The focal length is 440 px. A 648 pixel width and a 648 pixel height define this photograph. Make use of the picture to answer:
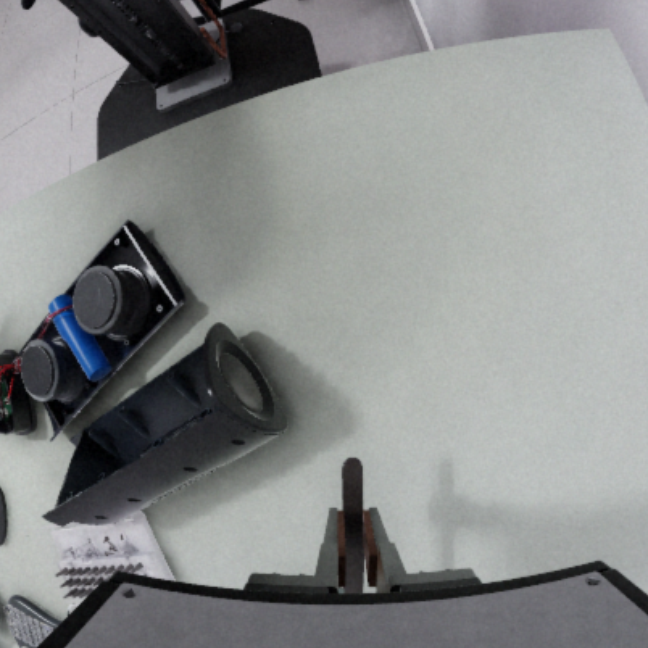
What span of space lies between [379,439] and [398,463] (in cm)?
1.9

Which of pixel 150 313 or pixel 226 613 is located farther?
pixel 150 313

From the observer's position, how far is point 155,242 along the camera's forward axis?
0.282 m

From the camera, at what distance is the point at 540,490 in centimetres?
22.8

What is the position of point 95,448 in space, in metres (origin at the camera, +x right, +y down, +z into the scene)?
(-0.164, 0.092, 0.278)

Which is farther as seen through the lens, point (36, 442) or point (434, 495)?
point (36, 442)

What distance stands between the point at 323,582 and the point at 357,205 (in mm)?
205

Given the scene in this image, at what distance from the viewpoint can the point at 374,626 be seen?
0.278 ft

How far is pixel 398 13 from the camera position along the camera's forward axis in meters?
1.008

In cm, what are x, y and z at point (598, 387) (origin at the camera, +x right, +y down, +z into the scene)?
(16.2, 4.0, 22.2)

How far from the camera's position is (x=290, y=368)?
261 millimetres

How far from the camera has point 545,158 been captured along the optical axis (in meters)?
0.230

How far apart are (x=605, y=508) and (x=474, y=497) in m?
0.089

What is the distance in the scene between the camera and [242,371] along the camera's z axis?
0.794 feet

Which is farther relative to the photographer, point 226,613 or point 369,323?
point 369,323

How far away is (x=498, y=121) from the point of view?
0.775 ft

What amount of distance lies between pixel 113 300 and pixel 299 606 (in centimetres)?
21.1

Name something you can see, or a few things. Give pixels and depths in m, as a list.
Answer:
- black curved cover [168,421]: 0.274 m
- black triangular ring [2,526]: 0.312 m
